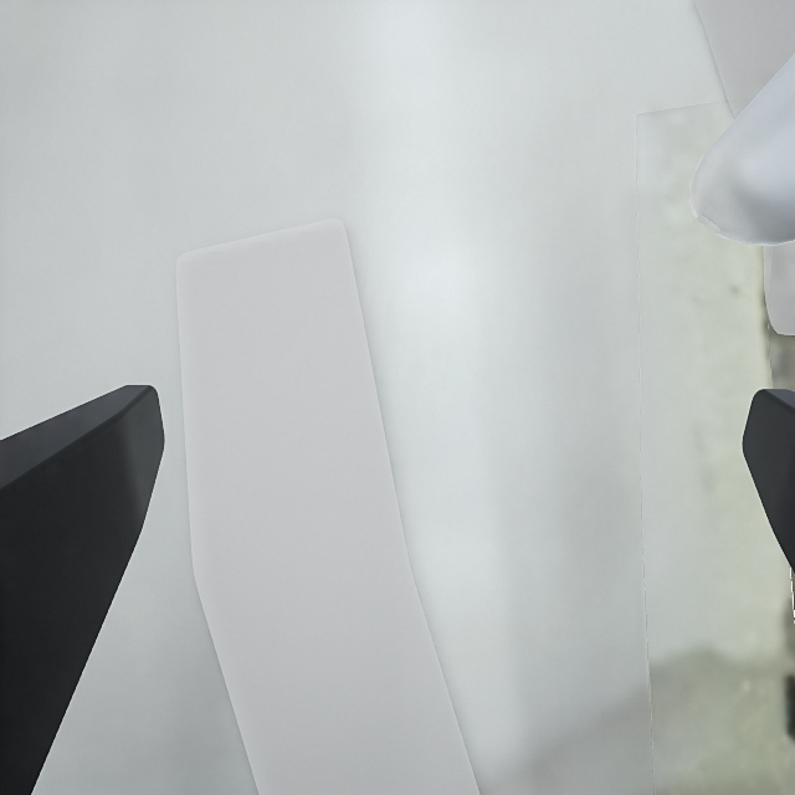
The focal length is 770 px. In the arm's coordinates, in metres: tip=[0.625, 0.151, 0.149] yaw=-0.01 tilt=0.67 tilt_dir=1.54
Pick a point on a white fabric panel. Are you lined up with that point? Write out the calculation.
White fabric panel: pixel (353, 706)
Where the gripper would land if it went straight down: (415, 489)
Gap right in the picture ≈ -0.020 m
Gap up in the picture ≈ -0.072 m
Picture right, in the arm's axes = (cos(yaw), sin(yaw)) = (cos(-0.01), sin(-0.01)) = (1.000, -0.010)
Picture up, in the arm's axes = (-sin(yaw), cos(yaw)) = (0.010, 1.000)
Move = gap right × picture right + gap up × picture up = -0.020 × (1.000, -0.010) + (-0.072) × (0.010, 1.000) = (-0.021, -0.072) m
Goal = tip + move = (0.625, 0.151) + (-0.021, -0.072) = (0.604, 0.079) m
Length of the move = √((-0.021)² + (-0.072)²) = 0.075 m
Lined up (within 0.02 m)? 0.075 ≥ 0.02, so no
